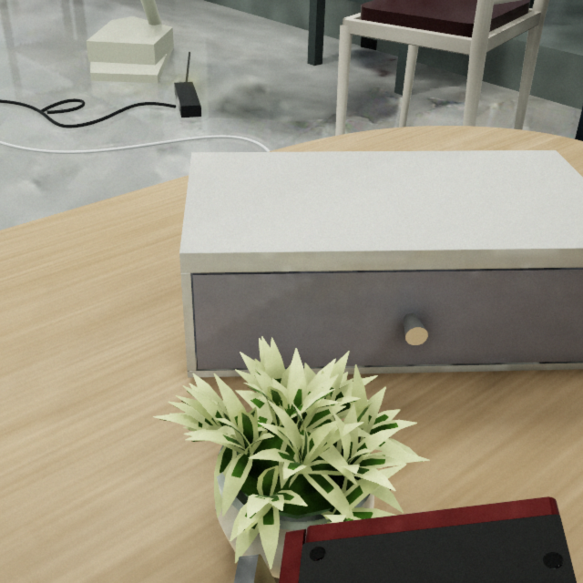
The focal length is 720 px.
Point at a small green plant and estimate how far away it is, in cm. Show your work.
Position in the image: (292, 455)
Edge pixels: (214, 490), (383, 395)
Apparent span = sqrt((383 - 214)^2 + (490 - 395)^2) = 194 px
Physical span ≈ 8.0 cm
Distance from the camera = focal length * physical span / apparent span = 720 * 8.0 / 194 = 29.7 cm
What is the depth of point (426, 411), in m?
0.39
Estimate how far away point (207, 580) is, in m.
0.30
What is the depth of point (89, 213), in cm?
58.1
